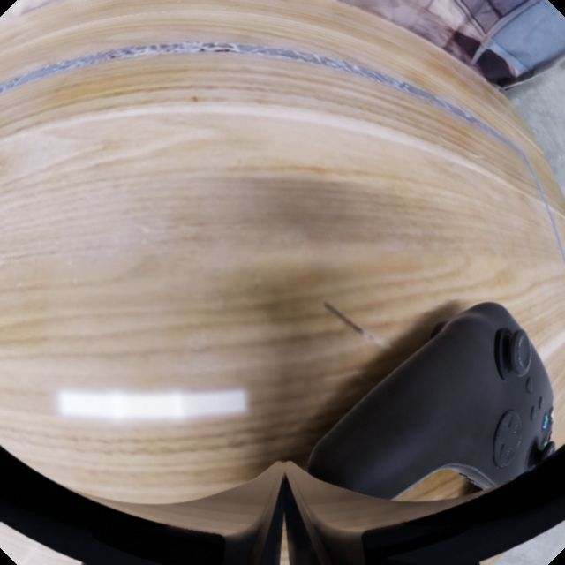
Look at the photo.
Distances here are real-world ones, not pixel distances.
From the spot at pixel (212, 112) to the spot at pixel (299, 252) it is 9.0 cm.
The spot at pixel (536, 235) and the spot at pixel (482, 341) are 24.6 cm apart.
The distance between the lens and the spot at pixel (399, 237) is 12.8 cm.
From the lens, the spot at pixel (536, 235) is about 19.4 cm away.
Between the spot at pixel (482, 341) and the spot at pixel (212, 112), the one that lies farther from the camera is the spot at pixel (212, 112).
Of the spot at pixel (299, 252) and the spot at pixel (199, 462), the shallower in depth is the spot at pixel (199, 462).
